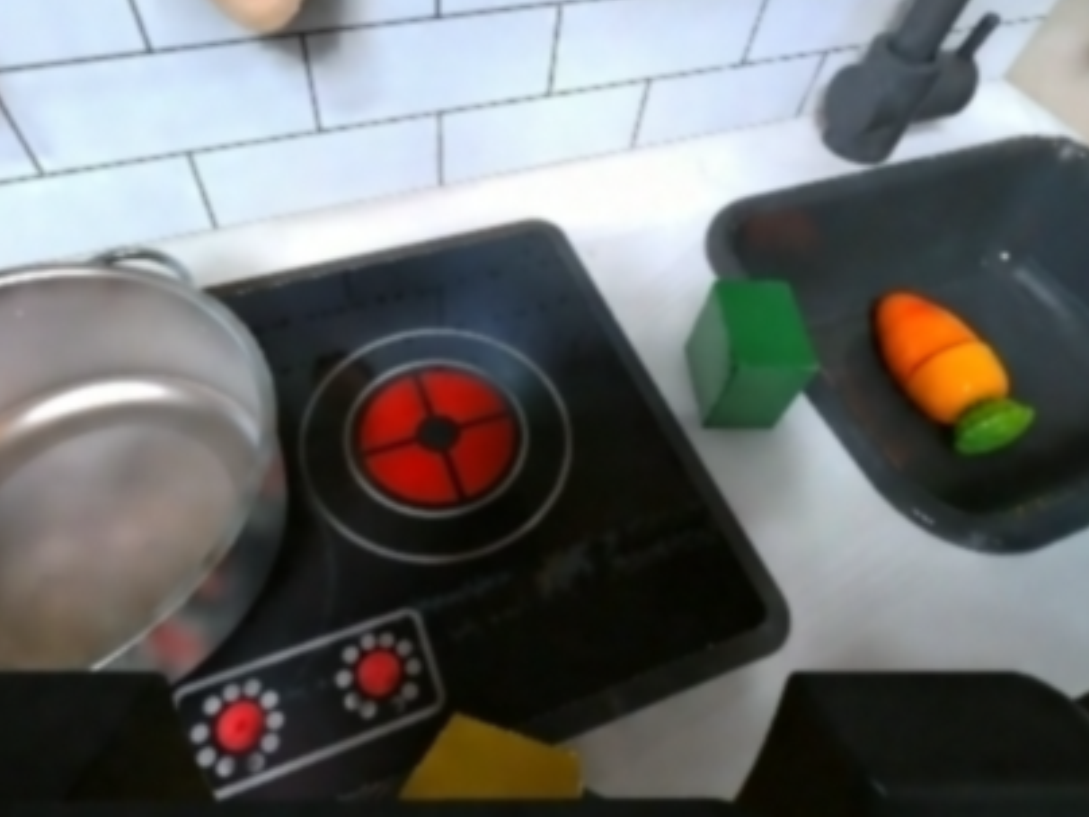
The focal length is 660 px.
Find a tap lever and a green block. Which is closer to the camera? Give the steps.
Tap lever: pixel (966, 90), depth ≈ 31.3 cm
Green block: pixel (761, 349), depth ≈ 21.0 cm
Comparison: 21.0 < 31.3
Answer: green block
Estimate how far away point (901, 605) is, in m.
0.20
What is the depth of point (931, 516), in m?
0.22
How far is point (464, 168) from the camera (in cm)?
29.9
